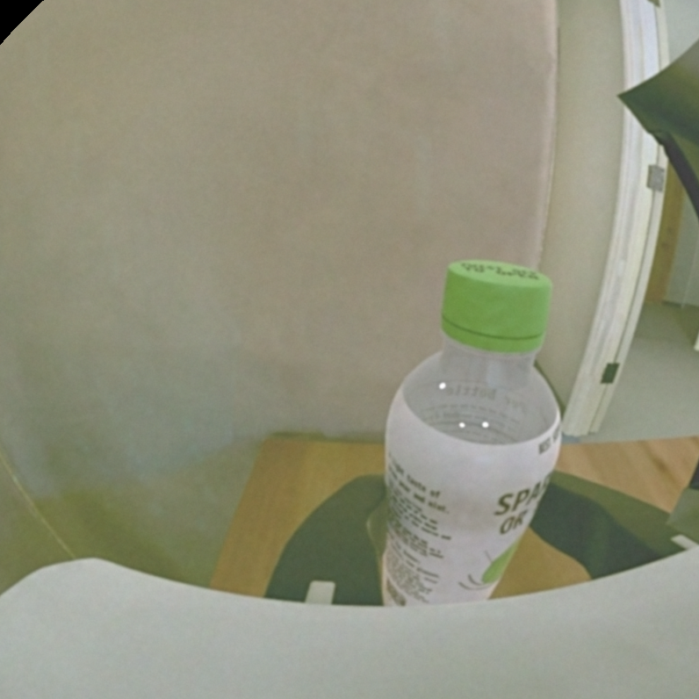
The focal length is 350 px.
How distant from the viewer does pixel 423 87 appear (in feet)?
0.783

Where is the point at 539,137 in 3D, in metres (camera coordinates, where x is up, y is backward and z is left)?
(0.198, -0.246, -0.164)

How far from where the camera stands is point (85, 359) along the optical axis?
37.3 centimetres

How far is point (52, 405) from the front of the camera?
41.4 centimetres

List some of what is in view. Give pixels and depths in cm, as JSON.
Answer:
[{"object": "white water bottle", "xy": [497, 418], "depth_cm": 8.4}]

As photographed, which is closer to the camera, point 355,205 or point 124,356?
point 355,205

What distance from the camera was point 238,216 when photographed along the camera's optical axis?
0.298 metres

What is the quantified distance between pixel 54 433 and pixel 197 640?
638 mm

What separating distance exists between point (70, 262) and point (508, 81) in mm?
488

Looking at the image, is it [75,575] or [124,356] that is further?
[124,356]

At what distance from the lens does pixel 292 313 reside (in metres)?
0.338

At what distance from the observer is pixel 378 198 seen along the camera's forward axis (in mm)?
286

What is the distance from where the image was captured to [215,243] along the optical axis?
1.015 feet

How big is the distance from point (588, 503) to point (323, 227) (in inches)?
11.18

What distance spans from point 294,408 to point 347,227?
0.203 m

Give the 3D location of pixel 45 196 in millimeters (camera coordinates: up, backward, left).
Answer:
(186, -280, 362)

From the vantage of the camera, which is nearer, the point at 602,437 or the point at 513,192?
the point at 513,192

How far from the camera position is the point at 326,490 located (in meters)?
0.312
